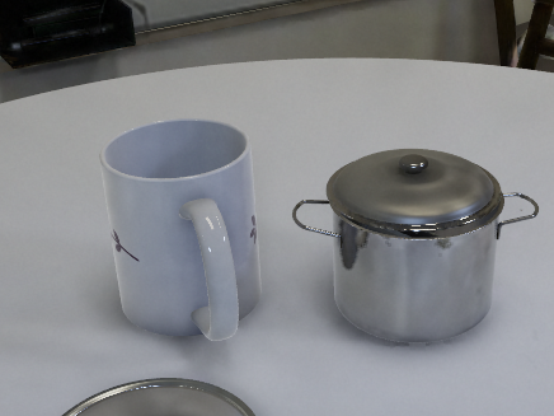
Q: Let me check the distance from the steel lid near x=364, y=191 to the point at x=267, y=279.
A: 4.0 in
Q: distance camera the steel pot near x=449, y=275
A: 17.7 in
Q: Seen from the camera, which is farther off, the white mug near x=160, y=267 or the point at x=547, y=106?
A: The point at x=547, y=106
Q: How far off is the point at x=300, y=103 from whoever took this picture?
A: 31.0 in
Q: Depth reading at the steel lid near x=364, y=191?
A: 18.3 in
